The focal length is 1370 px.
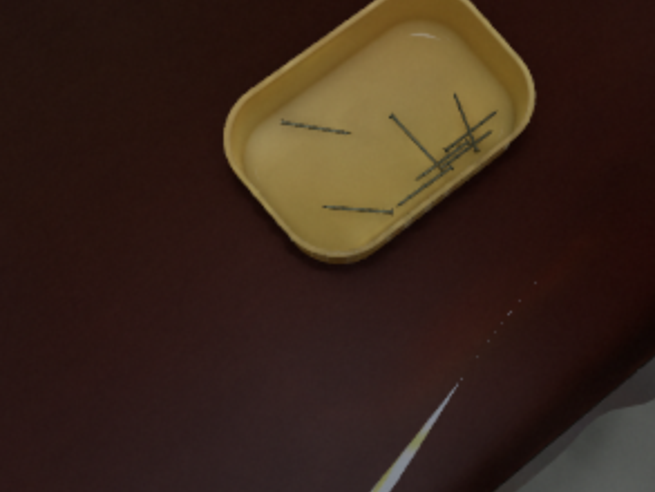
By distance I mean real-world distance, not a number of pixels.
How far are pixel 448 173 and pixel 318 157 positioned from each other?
0.362 feet

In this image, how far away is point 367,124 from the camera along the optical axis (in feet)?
3.90

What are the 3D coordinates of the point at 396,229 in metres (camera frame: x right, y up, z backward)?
(0.055, 0.014, -1.100)

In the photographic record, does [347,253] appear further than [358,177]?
No

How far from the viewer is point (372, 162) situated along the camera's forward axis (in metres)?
1.18

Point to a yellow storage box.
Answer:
(414, 74)

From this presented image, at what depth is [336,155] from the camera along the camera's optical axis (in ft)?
3.88

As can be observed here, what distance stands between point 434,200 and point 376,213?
0.246 ft

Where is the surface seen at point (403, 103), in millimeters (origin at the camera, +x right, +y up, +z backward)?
(66, 123, -1194)

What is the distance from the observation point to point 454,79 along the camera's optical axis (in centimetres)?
120.0

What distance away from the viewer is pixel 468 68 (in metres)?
1.20

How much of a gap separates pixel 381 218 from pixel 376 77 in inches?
5.02

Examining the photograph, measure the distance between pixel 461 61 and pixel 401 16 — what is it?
0.212 feet

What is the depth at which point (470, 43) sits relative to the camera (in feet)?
3.91

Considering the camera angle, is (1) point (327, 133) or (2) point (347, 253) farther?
(1) point (327, 133)

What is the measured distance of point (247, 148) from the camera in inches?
46.35

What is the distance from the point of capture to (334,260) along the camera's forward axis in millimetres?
1132
